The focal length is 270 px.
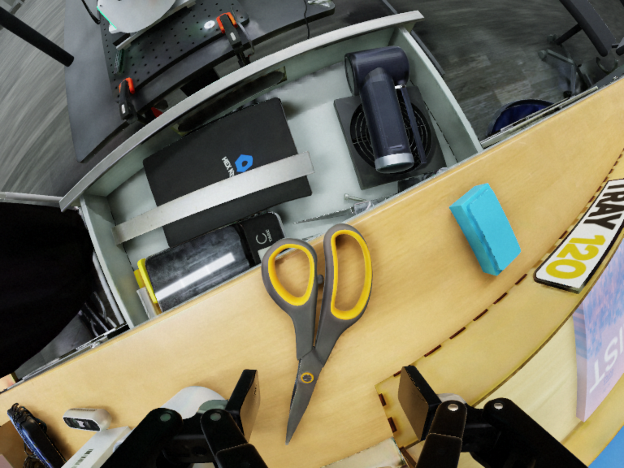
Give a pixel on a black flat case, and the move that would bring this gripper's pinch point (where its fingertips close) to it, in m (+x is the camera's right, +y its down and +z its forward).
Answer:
[246, 133], offset (-0.087, -0.195, 0.166)

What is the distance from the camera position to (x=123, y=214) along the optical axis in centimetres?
34.2

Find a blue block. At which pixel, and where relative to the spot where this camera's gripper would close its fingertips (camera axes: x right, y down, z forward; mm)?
(478, 228), offset (110, -81, 38)

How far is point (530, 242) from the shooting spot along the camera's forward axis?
19.0 centimetres

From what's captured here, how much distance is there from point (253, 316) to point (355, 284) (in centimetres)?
7.9

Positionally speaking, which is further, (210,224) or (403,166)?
(210,224)

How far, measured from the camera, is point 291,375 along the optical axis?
7.63 inches

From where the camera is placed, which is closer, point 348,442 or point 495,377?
point 495,377

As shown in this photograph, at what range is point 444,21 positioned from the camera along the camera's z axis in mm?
1114

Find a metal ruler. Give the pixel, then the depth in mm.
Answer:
(167, 214), 313 mm

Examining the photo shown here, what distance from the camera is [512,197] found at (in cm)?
18.9

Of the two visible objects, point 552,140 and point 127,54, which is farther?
point 127,54

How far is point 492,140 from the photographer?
1.151ft

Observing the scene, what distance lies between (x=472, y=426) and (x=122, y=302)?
379 mm

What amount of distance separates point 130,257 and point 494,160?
18.42 inches

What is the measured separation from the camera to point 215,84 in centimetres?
26.4

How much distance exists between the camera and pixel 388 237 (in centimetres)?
19.1

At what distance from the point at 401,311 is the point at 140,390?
0.253 metres

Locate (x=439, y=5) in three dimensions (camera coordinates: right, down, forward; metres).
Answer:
(0.789, -1.410, 1.109)

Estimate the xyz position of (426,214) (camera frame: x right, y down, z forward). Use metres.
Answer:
(0.086, -0.014, 0.190)

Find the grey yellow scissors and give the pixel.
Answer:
[305, 330]
